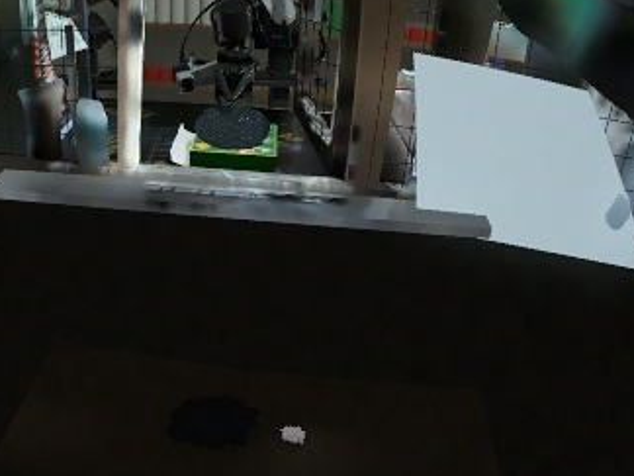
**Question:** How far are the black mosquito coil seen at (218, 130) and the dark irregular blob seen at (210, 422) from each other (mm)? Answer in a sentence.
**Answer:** In the real scene, the black mosquito coil seen at (218, 130) and the dark irregular blob seen at (210, 422) are separated by 464 millimetres, point to point.

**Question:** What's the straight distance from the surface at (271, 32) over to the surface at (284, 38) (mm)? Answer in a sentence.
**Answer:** Measured point to point, the surface at (271, 32) and the surface at (284, 38) are 173 millimetres apart.

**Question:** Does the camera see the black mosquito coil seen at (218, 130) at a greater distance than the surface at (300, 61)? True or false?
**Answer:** false

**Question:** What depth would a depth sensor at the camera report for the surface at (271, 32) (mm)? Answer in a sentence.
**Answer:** Seen from the camera, the surface at (271, 32) lies at a depth of 1079 millimetres.

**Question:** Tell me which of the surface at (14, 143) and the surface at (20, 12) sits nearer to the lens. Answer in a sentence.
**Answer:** Out of the surface at (14, 143) and the surface at (20, 12), closest to the camera is the surface at (20, 12).

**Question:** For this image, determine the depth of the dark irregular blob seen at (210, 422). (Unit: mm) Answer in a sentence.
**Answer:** Along the camera's viewing axis, the dark irregular blob seen at (210, 422) is 855 millimetres out.

